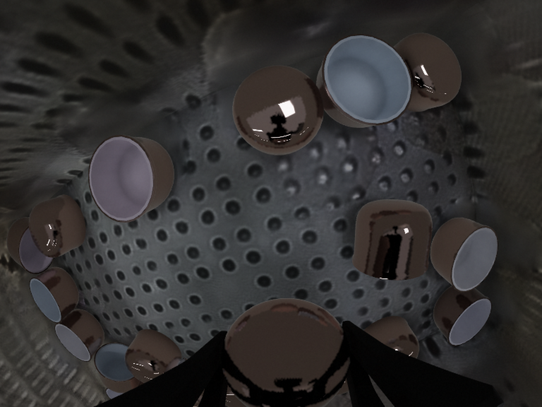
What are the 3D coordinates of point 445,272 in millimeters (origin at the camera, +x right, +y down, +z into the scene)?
(133, 52, 146)

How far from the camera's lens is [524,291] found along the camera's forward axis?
0.111m

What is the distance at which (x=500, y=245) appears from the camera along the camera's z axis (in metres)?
0.139

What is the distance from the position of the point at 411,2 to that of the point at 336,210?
0.481 ft

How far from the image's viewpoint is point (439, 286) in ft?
0.601

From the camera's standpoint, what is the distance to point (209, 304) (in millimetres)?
192

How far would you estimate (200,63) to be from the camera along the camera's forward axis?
0.106m

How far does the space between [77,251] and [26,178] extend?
10.8 centimetres

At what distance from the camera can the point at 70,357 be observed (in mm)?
178

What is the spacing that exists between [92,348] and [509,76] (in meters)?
0.423

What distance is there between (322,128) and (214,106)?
0.250 feet

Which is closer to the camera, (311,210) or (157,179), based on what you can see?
(157,179)

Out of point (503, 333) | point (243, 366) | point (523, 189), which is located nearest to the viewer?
point (243, 366)

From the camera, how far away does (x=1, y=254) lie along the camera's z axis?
0.141 meters

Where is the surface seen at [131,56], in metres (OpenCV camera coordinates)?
(-0.056, -0.059, 0.074)

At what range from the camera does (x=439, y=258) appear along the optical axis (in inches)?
6.08

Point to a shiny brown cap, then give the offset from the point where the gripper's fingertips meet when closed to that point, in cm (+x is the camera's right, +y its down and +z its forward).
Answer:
(284, 373), offset (-0.2, -0.5, -3.3)

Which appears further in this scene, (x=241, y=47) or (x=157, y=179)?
(x=157, y=179)
